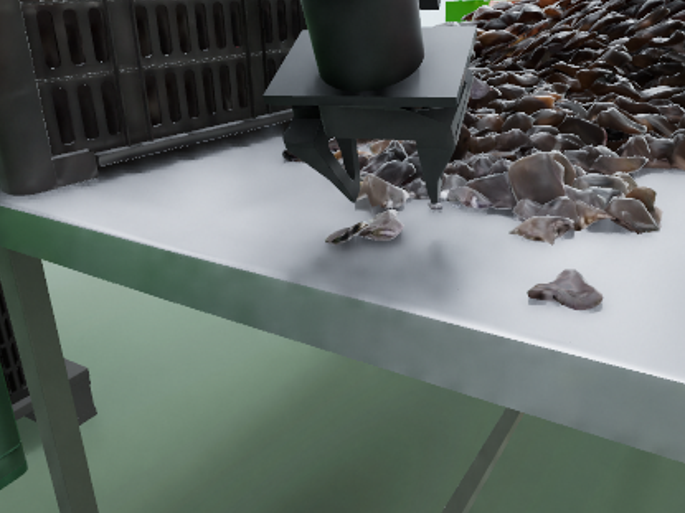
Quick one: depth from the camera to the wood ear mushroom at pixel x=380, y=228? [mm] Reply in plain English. Looks like 397mm.
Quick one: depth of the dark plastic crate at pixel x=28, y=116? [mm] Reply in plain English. Looks like 493mm.
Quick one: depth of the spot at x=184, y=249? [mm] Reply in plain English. Looks like 399mm.
